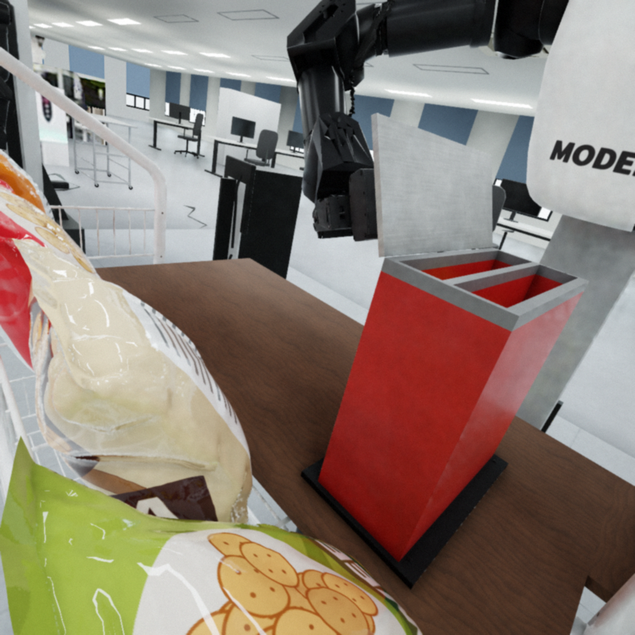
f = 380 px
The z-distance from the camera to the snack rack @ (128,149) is 53.7cm.
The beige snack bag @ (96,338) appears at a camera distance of 14.2cm.
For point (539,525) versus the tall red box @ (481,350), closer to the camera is the tall red box @ (481,350).
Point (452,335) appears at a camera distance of 19.1cm.
